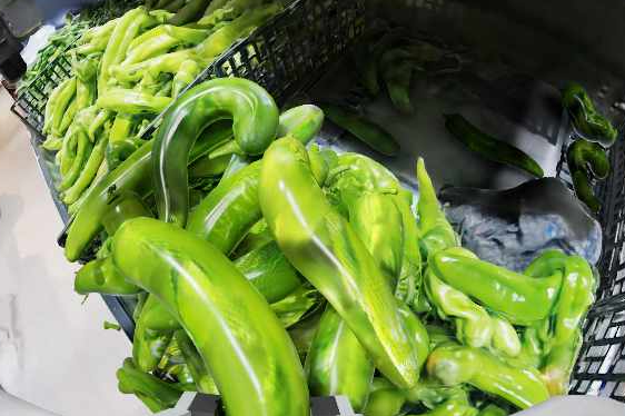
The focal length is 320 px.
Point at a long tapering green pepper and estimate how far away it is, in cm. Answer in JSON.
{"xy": [367, 296], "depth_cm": 14.1}
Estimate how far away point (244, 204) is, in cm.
22.2
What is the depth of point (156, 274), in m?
0.116
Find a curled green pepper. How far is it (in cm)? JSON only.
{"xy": [575, 158], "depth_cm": 33.8}
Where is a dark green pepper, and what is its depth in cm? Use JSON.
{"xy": [392, 38], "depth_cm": 52.7}
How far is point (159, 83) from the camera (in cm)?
47.2
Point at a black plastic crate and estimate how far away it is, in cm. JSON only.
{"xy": [341, 78], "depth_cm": 56.5}
